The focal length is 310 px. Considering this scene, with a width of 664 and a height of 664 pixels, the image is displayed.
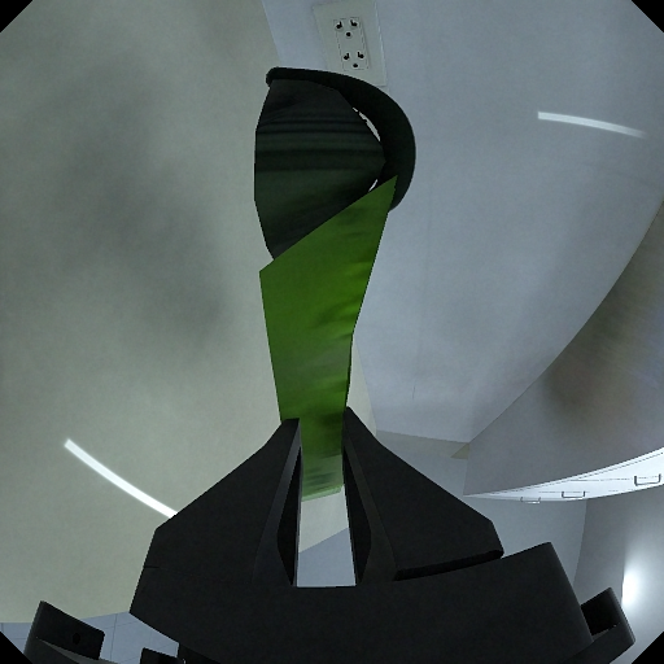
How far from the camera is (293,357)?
0.085 metres

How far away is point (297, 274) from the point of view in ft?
0.228

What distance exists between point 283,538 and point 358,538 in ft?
0.077

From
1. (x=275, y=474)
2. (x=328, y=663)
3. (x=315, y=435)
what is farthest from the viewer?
(x=315, y=435)

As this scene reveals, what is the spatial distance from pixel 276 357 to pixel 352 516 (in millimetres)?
57

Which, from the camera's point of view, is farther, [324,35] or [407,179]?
[324,35]

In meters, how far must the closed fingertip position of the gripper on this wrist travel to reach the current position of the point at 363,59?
0.385

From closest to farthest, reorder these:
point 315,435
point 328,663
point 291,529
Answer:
point 328,663
point 291,529
point 315,435

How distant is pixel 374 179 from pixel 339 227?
16 millimetres

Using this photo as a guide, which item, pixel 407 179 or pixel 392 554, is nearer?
pixel 392 554

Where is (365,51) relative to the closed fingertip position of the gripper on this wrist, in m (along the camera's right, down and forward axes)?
(0.042, -0.359, 0.135)

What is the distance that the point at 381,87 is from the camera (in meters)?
0.293

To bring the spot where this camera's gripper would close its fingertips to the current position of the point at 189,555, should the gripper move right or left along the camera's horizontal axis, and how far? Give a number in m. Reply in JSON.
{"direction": "left", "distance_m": 0.018}

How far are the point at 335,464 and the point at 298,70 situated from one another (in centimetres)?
13.9

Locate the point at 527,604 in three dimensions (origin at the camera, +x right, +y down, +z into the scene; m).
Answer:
(0.029, 0.040, 0.026)

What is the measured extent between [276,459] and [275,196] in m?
0.061

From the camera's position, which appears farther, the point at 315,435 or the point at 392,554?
the point at 315,435

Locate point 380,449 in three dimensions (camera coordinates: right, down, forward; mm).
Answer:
(12, 30, 75)

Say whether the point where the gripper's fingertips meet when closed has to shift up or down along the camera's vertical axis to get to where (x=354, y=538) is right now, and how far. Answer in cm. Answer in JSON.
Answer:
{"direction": "down", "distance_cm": 3.1}

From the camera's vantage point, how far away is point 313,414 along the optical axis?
0.100 meters

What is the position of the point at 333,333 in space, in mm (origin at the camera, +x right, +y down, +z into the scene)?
(1, 1, 86)

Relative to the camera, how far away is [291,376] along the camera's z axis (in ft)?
0.295

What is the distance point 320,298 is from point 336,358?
0.022 meters

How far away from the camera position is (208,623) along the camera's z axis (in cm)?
2.7

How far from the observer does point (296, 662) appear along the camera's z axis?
0.079 ft

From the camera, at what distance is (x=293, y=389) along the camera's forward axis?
0.304 ft

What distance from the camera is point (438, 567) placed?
36mm
